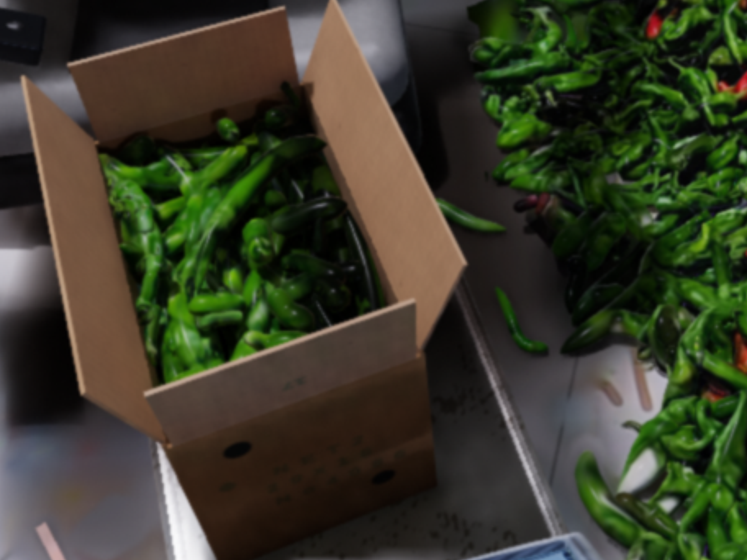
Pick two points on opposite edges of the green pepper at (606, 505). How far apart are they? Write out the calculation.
Real span ≈ 8.6 cm
Edges: (576, 463), (633, 543)
Span in pixels = √((633 − 576)² + (543 − 463)²) = 98 px
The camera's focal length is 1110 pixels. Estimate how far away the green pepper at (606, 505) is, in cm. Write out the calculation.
Depth = focal length × real span / span in pixels = 1110 × 8.6 / 98 = 97.4 cm
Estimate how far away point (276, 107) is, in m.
0.915
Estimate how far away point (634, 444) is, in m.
1.016
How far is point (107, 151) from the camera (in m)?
0.899
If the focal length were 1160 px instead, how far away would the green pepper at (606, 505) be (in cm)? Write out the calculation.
Depth = focal length × real span / span in pixels = 1160 × 8.6 / 98 = 101.8 cm
